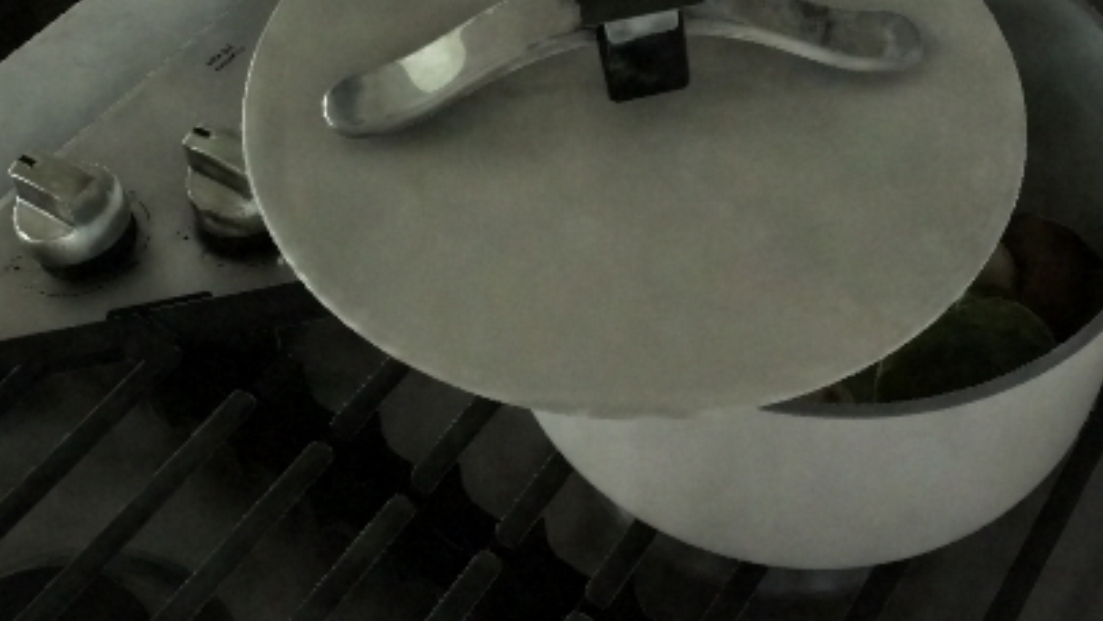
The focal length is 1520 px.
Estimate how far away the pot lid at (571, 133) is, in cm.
38.4
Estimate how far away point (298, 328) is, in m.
0.585
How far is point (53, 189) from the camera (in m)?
0.576
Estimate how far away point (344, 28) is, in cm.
40.9
